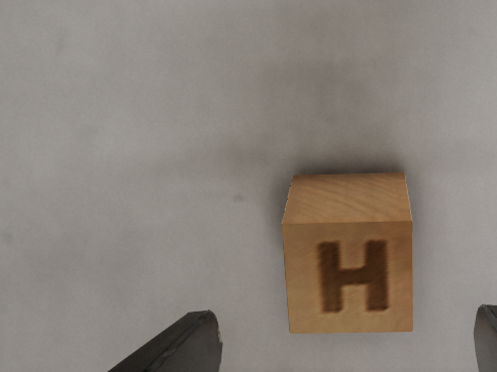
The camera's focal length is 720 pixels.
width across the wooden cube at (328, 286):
29 mm
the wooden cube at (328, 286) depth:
167 mm
